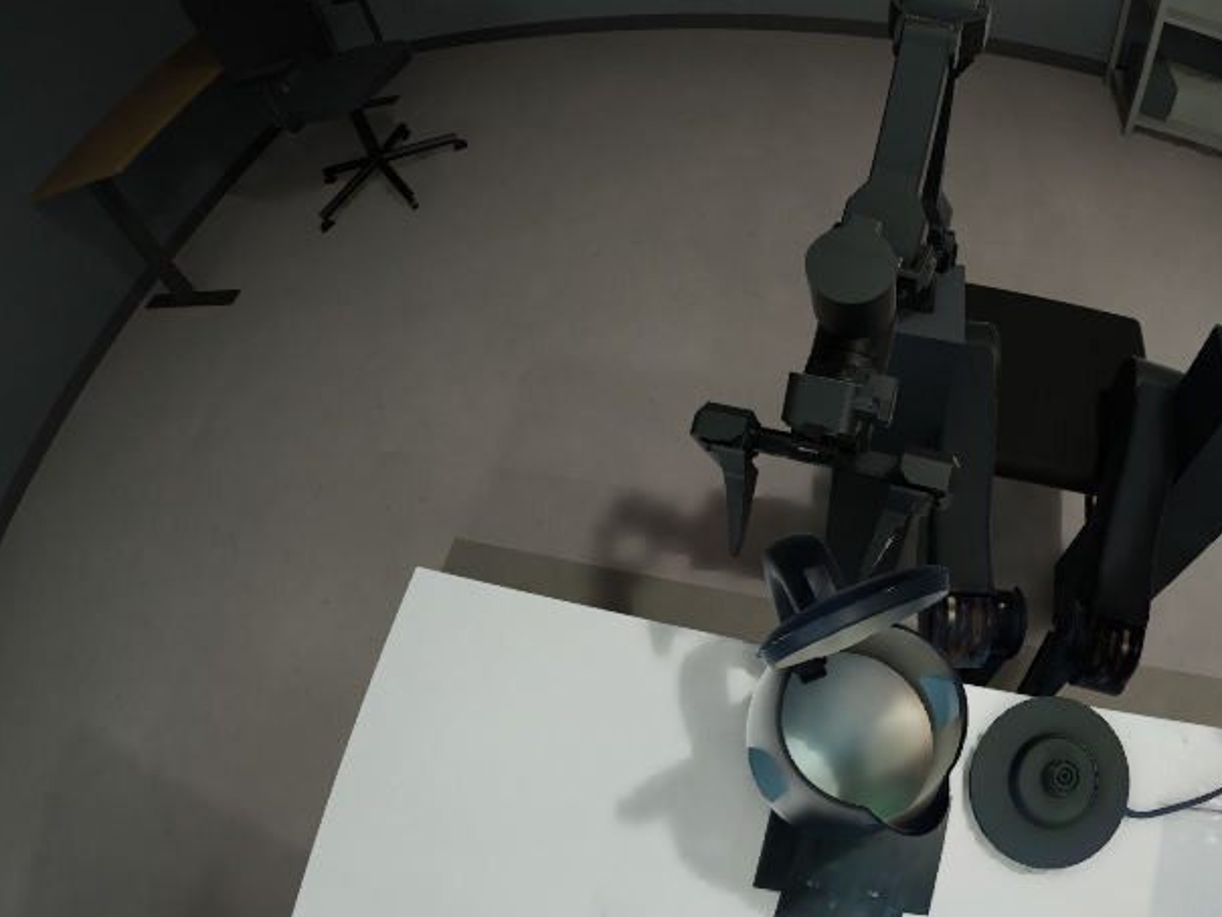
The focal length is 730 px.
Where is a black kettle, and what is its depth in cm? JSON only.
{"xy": [822, 725], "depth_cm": 57.4}
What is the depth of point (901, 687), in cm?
57.9
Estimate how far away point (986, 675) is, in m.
0.907
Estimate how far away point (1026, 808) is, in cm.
52.6
